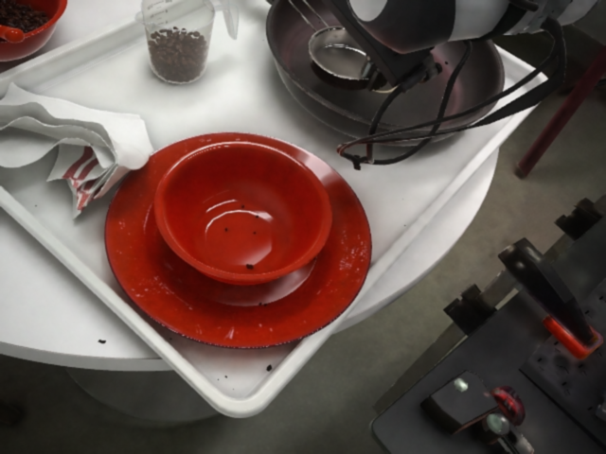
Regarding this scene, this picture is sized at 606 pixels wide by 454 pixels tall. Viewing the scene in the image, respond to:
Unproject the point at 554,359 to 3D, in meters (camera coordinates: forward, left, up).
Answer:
(0.471, -0.206, -0.109)

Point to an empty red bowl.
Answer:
(258, 200)

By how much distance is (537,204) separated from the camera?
67.59 inches

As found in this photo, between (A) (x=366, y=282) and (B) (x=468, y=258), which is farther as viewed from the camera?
(B) (x=468, y=258)

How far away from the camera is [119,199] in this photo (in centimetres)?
55.6

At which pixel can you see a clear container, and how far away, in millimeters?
(200,16), 691 millimeters

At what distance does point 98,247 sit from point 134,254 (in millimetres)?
45

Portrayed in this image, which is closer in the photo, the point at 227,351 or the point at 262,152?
the point at 227,351

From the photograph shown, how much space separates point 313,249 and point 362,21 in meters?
0.207

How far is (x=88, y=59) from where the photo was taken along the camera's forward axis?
68.3 centimetres

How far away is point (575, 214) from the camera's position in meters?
0.645

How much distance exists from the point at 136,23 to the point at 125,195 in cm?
27.0

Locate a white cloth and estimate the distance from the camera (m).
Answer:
(86, 161), 0.576 m

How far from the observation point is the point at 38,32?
2.060ft

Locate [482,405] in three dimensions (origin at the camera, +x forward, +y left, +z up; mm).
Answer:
(415, -130, -129)

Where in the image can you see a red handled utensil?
(16, 35)

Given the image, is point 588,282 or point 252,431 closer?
point 588,282

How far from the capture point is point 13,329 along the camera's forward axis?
489 millimetres

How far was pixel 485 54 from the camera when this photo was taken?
0.776 meters

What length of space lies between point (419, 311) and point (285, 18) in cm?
87.4

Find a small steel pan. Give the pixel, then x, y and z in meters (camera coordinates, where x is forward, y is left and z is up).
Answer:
[346,66], at (0.700, -0.053, 0.196)

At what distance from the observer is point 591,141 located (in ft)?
6.372
